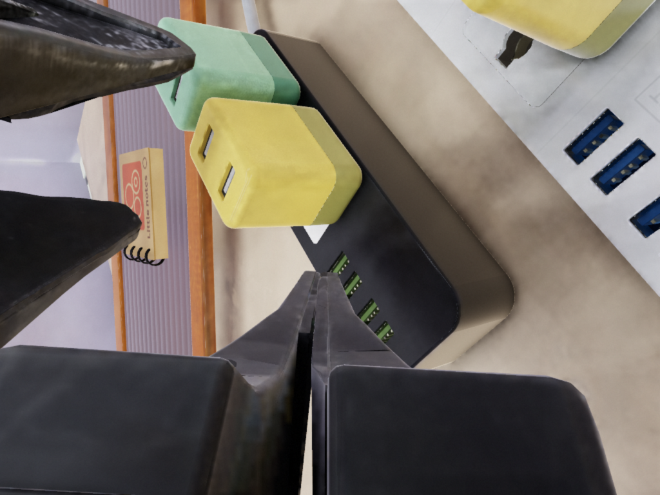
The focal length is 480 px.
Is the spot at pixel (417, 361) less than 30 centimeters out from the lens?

Yes

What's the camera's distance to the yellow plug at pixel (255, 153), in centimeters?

14.4 centimeters

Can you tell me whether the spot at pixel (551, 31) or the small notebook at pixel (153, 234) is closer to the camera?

The spot at pixel (551, 31)

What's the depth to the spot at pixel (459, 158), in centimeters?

17.4 centimeters

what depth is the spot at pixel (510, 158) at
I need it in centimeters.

15.9 centimeters

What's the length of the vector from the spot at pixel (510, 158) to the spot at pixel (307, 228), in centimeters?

8.1 centimeters

